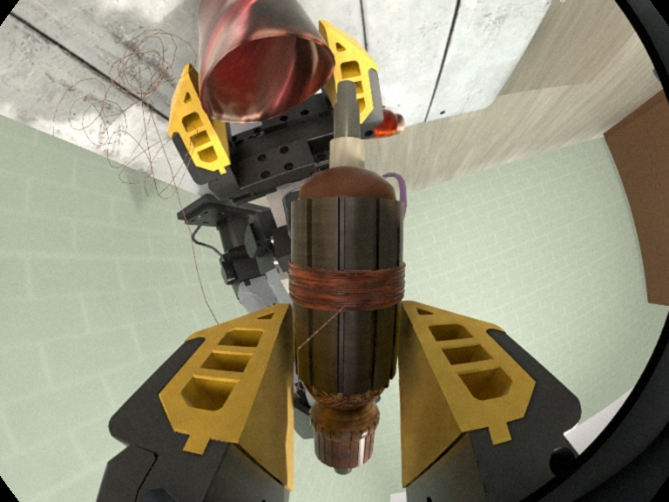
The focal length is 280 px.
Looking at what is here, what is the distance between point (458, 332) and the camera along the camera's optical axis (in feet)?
0.238

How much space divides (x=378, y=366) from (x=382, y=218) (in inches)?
1.57

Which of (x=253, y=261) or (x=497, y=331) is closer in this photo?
(x=497, y=331)

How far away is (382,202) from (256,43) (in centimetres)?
17.1

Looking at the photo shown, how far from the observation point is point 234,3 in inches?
3.53

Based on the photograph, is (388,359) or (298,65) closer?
(388,359)

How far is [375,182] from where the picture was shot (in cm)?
6.9

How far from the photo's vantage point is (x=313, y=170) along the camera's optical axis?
0.585 feet

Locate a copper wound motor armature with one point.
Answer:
(331,248)

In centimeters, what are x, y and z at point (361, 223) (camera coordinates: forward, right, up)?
(6.6, 0.7, 0.7)

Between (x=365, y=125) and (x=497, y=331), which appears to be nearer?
(x=497, y=331)

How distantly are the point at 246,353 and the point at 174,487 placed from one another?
1.51 inches

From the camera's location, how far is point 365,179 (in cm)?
6.8

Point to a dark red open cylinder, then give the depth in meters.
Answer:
(250, 47), 0.152 meters

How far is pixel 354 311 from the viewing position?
67 millimetres

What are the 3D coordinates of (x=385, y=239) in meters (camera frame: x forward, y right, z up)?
(0.068, 0.013, 0.003)

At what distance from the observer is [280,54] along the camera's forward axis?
144mm

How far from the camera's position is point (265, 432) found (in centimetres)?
4.8

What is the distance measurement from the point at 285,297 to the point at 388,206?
0.256 metres
